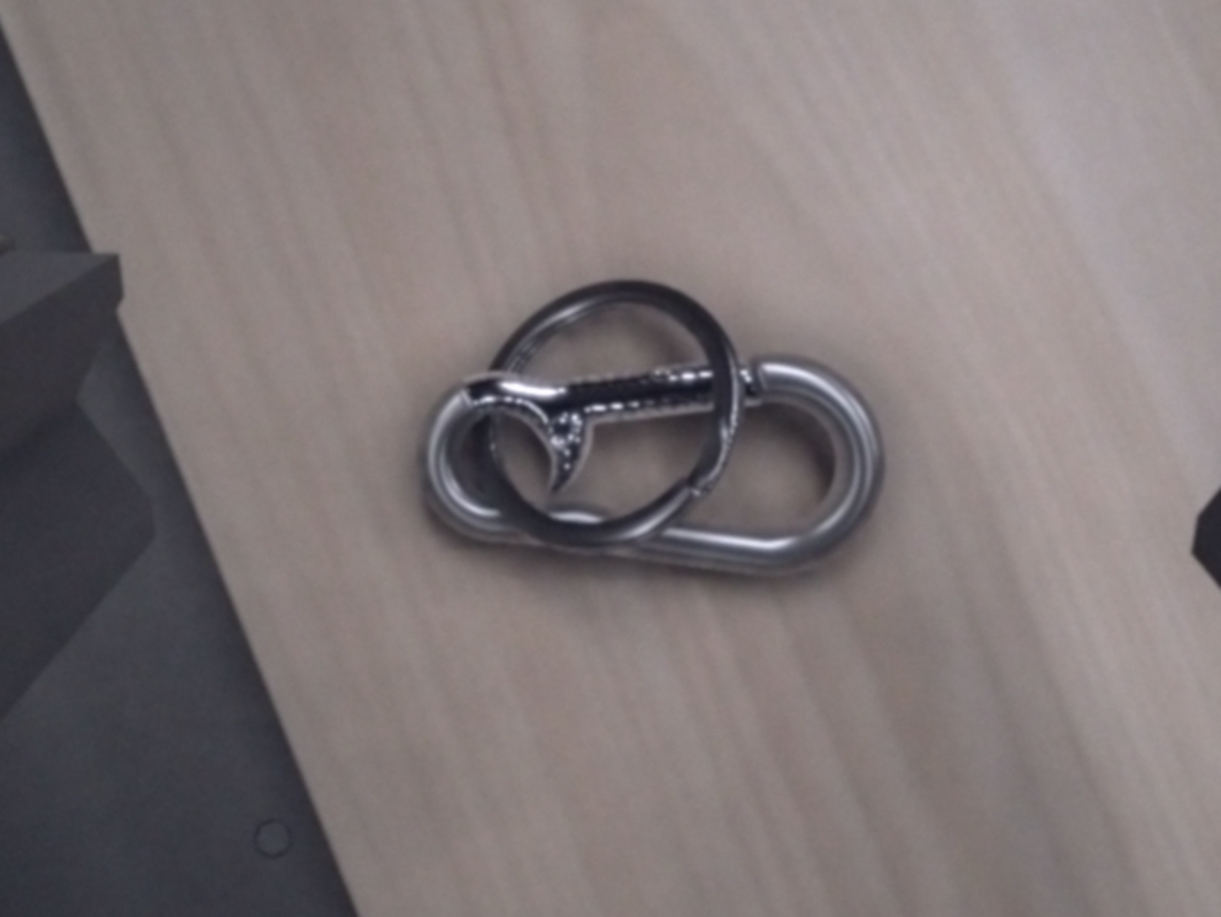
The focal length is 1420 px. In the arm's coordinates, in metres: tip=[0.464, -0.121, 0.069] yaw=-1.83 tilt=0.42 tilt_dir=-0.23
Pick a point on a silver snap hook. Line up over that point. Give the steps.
Silver snap hook: at (811, 537)
Going straight down, the gripper lands at: (673, 407)
Gap right in the image ≈ 0.014 m
Gap up in the image ≈ -0.014 m
Image right, in the arm's axes = (cos(yaw), sin(yaw)) = (cos(-1.83), sin(-1.83)) = (-0.256, -0.967)
Image up, in the arm's axes = (-sin(yaw), cos(yaw)) = (0.967, -0.256)
Move = gap right × image right + gap up × image up = 0.014 × (-0.256, -0.967) + (-0.014) × (0.967, -0.256) = (-0.017, -0.010) m
Target = tip + move = (0.464, -0.121) + (-0.017, -0.010) = (0.447, -0.131) m
Length of the move = √((-0.017)² + (-0.010)²) = 0.01972 m
Lined up before moving (within 0.02 m)? 0.01972 < 0.02, so yes
